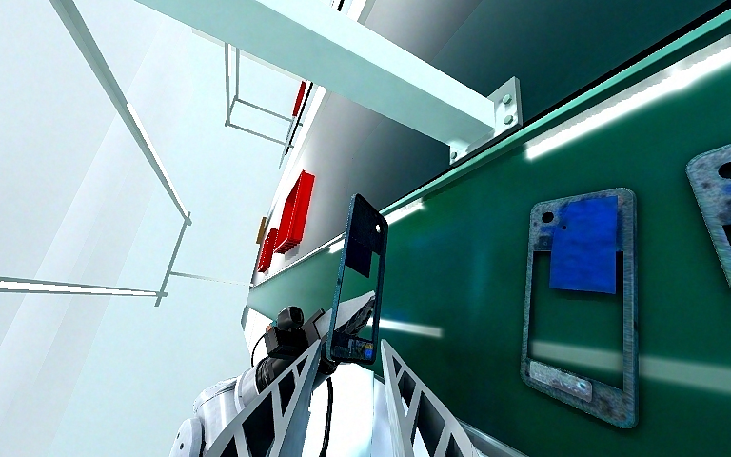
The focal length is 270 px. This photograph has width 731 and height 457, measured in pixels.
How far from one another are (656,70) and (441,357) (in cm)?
33.4

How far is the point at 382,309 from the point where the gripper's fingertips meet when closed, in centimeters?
39.9

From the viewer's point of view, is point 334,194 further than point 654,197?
Yes

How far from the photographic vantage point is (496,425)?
250 millimetres

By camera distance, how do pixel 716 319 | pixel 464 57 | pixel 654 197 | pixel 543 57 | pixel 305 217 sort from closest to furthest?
pixel 716 319 → pixel 654 197 → pixel 543 57 → pixel 464 57 → pixel 305 217

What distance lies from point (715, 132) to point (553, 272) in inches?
5.15

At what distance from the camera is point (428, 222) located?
1.384ft

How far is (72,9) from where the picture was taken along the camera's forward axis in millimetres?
1069

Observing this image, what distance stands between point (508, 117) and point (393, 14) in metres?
0.749

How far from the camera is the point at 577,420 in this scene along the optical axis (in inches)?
7.75

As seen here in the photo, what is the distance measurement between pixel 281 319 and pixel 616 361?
1.080 ft

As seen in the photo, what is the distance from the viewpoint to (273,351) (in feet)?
0.846

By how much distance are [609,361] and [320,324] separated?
0.251 m

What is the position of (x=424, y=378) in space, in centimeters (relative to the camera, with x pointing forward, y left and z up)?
(34.8, -7.8, -19.7)

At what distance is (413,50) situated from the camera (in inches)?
23.71

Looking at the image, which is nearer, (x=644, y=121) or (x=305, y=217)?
(x=644, y=121)

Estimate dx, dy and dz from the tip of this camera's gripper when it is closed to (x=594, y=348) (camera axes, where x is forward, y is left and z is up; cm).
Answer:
(9.4, -17.6, -4.5)

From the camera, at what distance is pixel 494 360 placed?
0.267 meters

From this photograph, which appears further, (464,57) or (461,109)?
(464,57)

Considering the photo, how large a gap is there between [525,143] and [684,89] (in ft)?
0.385

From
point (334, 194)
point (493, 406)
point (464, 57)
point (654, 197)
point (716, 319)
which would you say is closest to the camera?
point (716, 319)

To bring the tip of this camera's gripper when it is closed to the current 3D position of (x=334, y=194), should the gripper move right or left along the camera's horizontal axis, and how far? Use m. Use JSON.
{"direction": "left", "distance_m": 0.104}

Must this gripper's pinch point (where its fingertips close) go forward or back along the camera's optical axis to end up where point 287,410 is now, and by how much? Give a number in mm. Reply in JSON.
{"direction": "back", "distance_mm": 33}

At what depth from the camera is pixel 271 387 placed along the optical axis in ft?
0.256

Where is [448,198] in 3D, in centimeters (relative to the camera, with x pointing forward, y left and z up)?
(39.1, -12.3, 4.4)

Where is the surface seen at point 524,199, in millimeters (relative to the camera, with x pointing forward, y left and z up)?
(279, -167, 30)

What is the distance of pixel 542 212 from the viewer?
0.252 m
